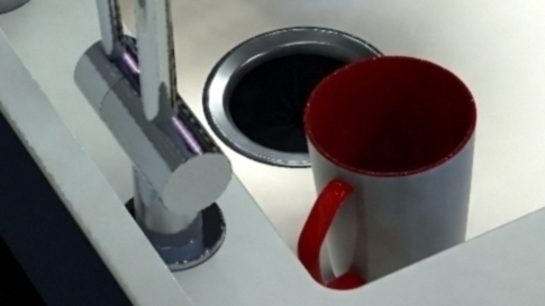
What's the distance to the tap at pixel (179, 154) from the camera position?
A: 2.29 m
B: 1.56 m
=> B: 1.56 m
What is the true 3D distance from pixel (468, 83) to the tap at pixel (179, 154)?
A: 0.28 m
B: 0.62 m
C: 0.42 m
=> C: 0.42 m
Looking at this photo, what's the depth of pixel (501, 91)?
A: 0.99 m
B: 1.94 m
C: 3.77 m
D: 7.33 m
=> B: 1.94 m
